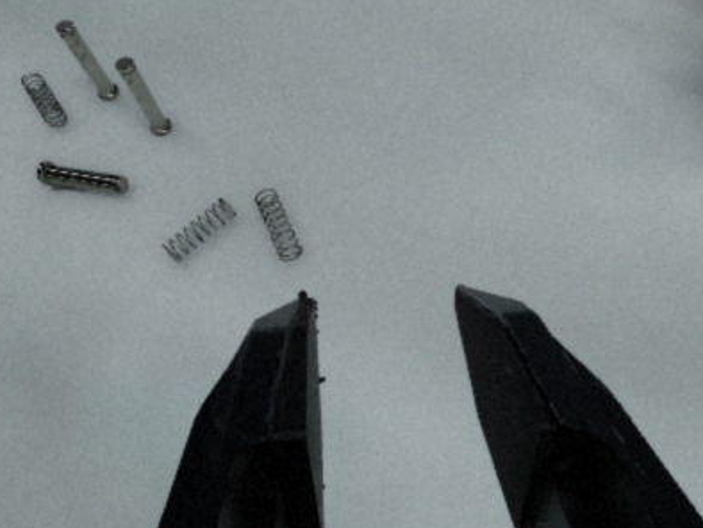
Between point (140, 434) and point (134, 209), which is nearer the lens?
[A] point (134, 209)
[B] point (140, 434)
[B] point (140, 434)
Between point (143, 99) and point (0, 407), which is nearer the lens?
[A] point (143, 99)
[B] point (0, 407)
[B] point (0, 407)
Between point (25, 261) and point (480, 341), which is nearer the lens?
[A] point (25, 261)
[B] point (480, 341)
[B] point (480, 341)
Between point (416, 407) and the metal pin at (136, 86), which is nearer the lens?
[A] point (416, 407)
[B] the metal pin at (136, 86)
[A] point (416, 407)
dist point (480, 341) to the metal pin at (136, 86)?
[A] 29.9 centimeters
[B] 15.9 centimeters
[A] 29.9 centimeters
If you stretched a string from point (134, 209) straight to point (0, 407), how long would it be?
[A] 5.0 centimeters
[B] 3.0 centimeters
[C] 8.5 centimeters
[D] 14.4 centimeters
[D] 14.4 centimeters
